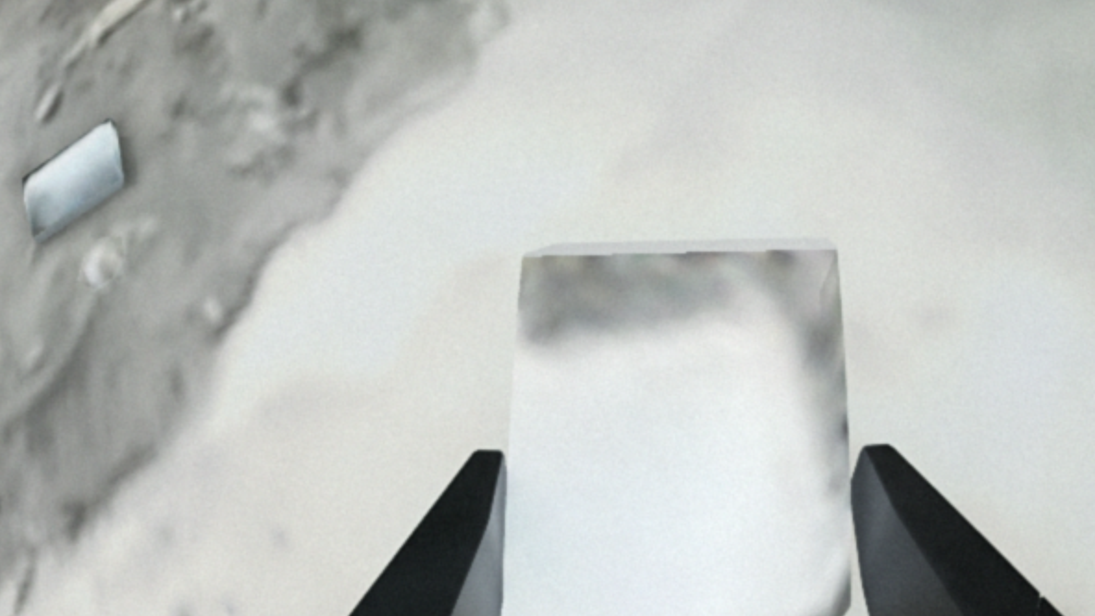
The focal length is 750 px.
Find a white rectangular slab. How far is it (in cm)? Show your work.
Position in the image: (642, 428)
Opposite edges: (509, 440), (848, 440)
Apparent size = 848 - 509 = 339 px
True size ~ 4.8 cm
Depth = focal length * true size / apparent size = 750 * 4.8 / 339 = 10.6 cm
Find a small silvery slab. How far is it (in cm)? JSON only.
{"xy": [45, 198], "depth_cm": 23.2}
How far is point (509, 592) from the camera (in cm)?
9.5
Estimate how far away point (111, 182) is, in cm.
23.8
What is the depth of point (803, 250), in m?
0.11
